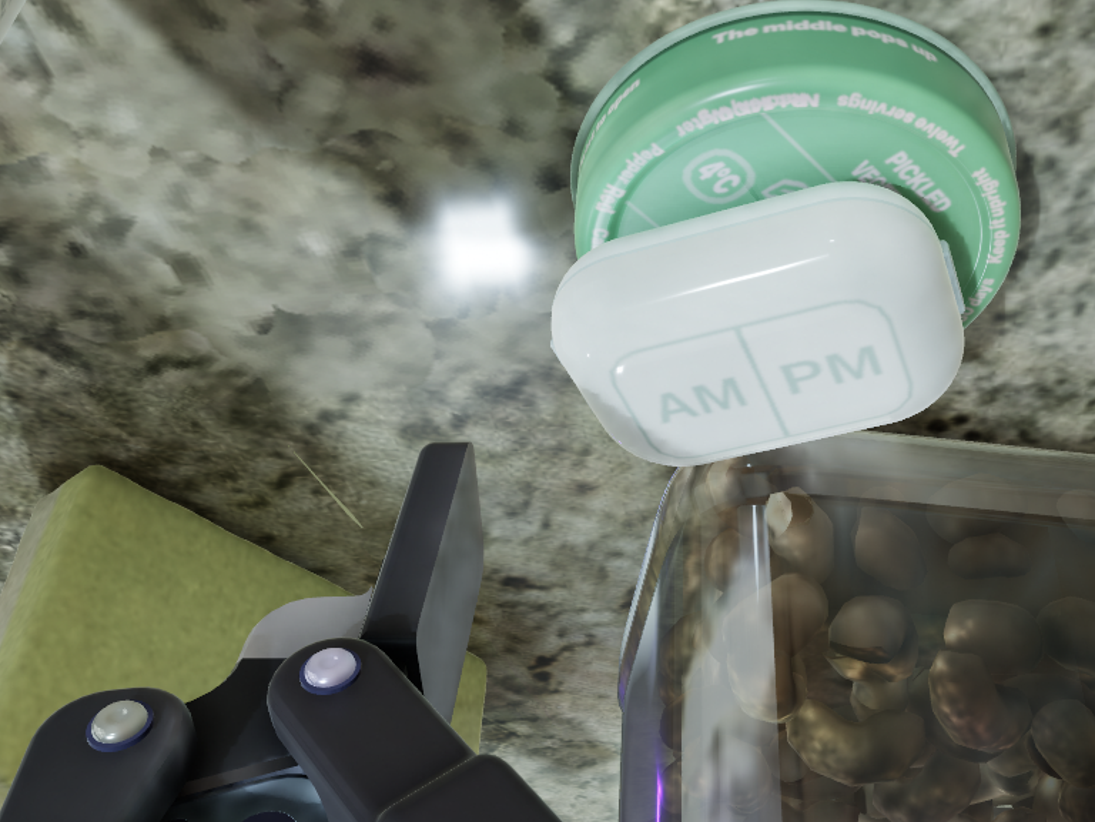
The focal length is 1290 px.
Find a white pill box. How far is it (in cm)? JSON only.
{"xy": [649, 327], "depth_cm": 18.5}
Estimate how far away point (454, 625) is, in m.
0.154
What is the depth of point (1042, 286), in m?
0.234
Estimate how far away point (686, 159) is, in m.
0.189
